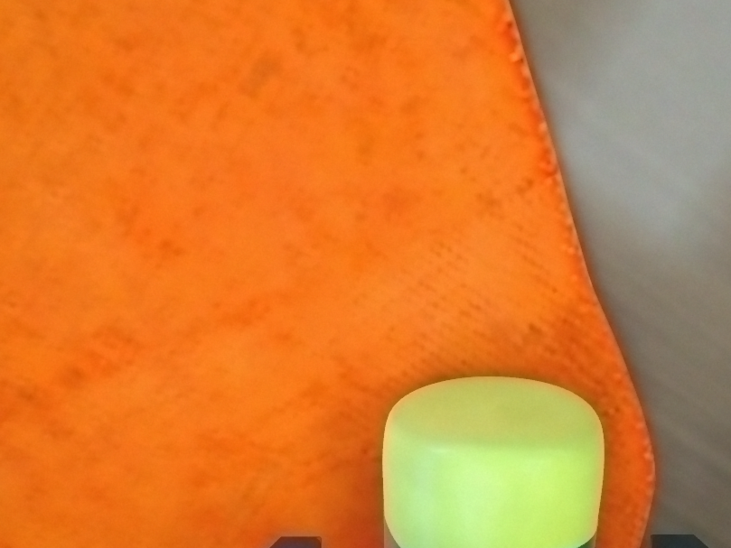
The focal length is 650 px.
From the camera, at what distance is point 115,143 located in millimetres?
103

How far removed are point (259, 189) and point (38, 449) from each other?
59 mm

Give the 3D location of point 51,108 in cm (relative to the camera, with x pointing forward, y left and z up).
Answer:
(10.2, 4.5, 2.4)

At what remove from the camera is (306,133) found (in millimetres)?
102

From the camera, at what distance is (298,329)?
10.9 cm

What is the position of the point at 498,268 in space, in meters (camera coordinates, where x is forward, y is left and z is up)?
(0.105, -0.022, 0.001)

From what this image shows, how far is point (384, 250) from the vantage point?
0.347 ft

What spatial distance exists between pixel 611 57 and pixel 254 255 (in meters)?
0.06

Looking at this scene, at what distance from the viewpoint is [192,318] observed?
0.357 ft

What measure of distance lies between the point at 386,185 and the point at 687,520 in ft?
0.28

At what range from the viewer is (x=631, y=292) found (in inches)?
4.30

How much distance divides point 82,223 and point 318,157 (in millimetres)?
38

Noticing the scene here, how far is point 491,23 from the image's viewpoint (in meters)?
0.10

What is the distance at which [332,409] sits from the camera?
11.2 centimetres

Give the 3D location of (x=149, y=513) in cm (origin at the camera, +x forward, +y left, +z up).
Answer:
(11.7, 3.8, -4.2)

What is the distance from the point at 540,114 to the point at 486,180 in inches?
0.50

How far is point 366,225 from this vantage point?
0.10 metres
